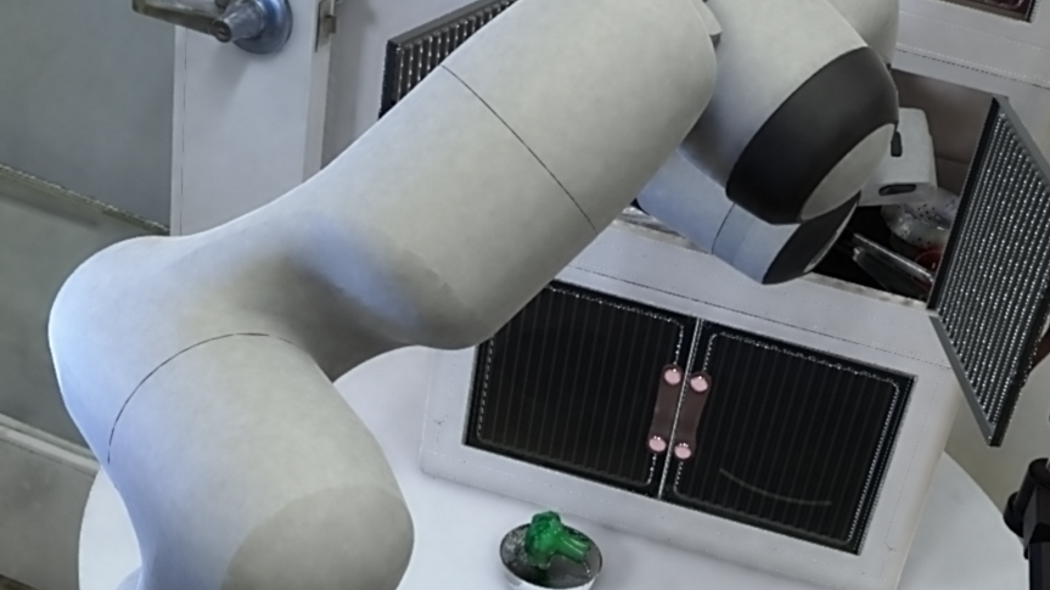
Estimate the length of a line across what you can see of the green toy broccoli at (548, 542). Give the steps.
Real size ~ 5.5 cm
Edge pixels: (528, 526), (575, 564)
Size in pixels = sqrt((575 - 528)**2 + (564 - 526)**2) = 60 px
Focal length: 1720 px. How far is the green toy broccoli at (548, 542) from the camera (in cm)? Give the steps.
Depth = focal length * real size / size in pixels = 1720 * 5.5 / 60 = 157.7 cm
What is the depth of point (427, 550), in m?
1.59
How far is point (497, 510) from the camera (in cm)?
165.1
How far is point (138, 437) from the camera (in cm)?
76.6
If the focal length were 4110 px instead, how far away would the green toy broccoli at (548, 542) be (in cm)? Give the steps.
Depth = focal length * real size / size in pixels = 4110 * 5.5 / 60 = 376.8 cm
